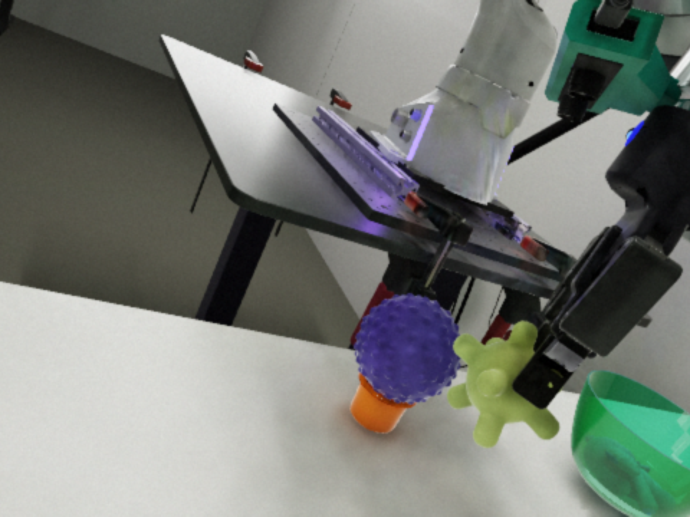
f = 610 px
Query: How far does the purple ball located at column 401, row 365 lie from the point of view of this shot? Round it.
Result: 44 centimeters or so.
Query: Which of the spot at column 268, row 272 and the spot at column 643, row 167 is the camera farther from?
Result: Looks like the spot at column 268, row 272.
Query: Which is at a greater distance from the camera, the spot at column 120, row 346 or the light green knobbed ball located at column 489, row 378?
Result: Probably the spot at column 120, row 346.
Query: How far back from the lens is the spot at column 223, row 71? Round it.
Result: Somewhere near 117 centimeters.
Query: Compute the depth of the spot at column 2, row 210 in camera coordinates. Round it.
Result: 185 centimeters, roughly.
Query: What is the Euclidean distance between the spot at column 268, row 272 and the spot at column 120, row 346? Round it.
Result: My estimate is 181 centimeters.
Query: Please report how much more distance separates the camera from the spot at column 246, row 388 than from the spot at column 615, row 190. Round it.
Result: 12 centimeters.
